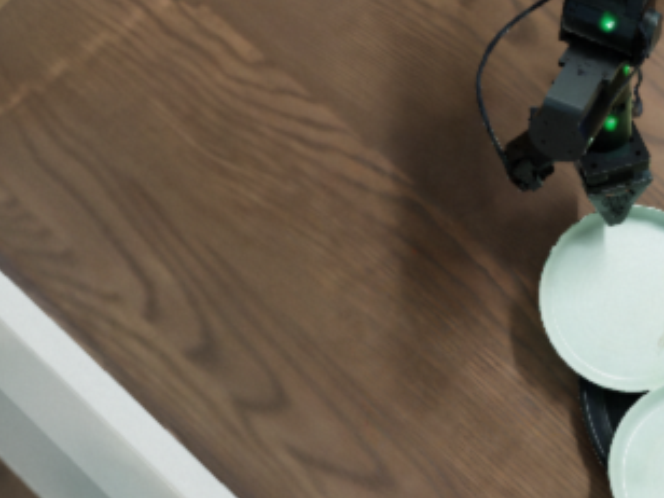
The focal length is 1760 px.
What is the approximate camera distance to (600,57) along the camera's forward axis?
5.126 feet

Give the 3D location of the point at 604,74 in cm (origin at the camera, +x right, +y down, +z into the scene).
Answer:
(24.1, -15.4, 154.9)

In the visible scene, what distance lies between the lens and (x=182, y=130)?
1.934 metres

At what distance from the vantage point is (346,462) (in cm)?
179.4

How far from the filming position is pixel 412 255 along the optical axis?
72.40 inches

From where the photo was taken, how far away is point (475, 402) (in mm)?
1782

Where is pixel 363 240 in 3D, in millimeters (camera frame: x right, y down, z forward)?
(33, -9, 1855)

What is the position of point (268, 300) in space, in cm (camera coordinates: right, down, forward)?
(-6.4, 5.2, 185.9)

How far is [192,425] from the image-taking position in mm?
1840

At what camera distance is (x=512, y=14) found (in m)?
1.890

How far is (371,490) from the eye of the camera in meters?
1.781

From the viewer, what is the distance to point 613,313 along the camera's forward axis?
5.736ft
